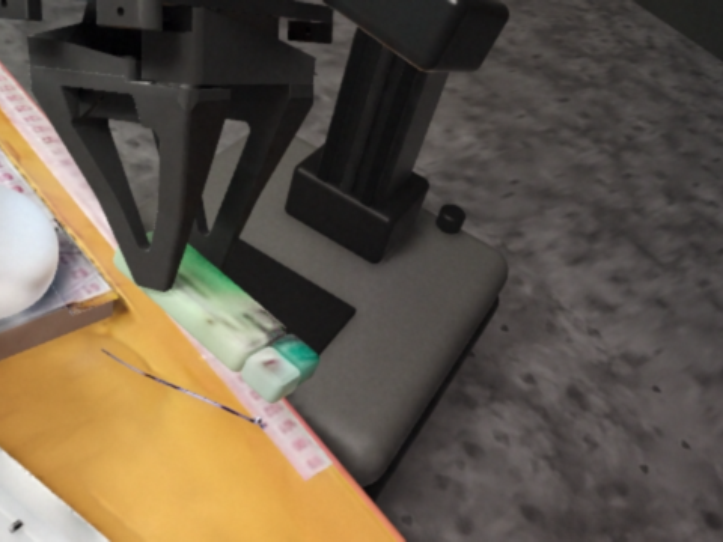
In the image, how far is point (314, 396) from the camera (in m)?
0.90

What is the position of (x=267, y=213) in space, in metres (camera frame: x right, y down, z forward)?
(-0.132, -0.081, 1.098)

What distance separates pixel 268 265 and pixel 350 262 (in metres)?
0.12

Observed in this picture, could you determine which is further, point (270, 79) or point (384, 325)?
point (384, 325)

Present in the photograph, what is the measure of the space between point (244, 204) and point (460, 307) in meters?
0.80

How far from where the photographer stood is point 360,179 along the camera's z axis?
3.368ft

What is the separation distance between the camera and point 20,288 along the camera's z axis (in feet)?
1.01

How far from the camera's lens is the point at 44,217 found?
0.33 m

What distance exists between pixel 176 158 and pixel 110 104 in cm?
3.2

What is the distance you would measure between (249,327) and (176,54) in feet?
0.32

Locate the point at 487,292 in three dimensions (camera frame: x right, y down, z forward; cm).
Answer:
(18.1, 3.1, 111.5)

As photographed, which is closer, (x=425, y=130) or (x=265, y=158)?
(x=265, y=158)

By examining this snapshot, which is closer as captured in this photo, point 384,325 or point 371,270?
point 384,325

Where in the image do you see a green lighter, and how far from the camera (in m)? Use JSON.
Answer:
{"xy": [234, 327], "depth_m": 0.274}

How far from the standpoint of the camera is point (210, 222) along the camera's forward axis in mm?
1056

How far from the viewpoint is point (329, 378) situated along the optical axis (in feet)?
3.02

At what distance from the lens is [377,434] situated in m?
0.88

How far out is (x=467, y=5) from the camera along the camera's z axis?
20.2 centimetres
